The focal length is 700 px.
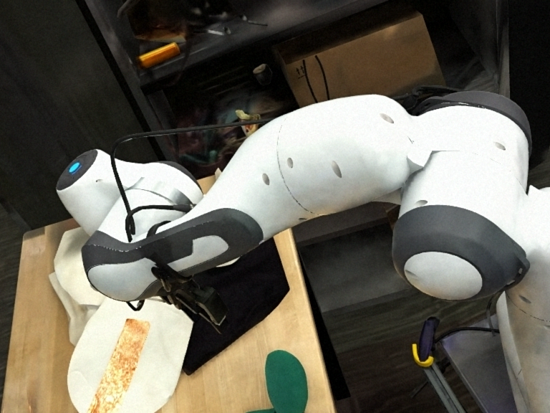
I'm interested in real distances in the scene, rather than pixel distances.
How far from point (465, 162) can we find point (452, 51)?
158.3cm

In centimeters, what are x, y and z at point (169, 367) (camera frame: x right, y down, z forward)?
(-18.7, 28.4, 125.1)

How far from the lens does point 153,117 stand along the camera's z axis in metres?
1.82

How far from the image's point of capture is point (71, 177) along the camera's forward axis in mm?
866

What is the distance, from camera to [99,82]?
5.631 feet

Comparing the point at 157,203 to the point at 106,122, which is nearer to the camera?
the point at 157,203

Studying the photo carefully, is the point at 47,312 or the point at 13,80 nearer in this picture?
the point at 47,312

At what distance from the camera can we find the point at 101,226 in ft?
2.71

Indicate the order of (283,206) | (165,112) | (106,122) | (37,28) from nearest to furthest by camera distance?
(283,206)
(37,28)
(106,122)
(165,112)

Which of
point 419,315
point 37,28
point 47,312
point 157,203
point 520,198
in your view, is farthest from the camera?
point 419,315

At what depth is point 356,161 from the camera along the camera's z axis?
0.62 m

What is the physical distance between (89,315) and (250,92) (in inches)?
42.02

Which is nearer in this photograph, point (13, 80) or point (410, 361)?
point (13, 80)

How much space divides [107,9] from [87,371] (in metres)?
1.01

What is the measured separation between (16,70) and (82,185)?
34.65 inches

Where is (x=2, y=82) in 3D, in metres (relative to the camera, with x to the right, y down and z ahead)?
(-0.618, -0.280, 1.619)

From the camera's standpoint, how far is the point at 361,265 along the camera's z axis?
259.4cm

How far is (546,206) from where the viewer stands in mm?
637

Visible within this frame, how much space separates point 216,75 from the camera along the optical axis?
2264 mm

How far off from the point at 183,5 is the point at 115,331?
856mm

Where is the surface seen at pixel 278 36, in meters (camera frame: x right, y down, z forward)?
(0.010, -0.415, 1.716)

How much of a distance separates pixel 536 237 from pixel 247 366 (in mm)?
722

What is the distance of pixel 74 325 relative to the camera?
4.501 feet
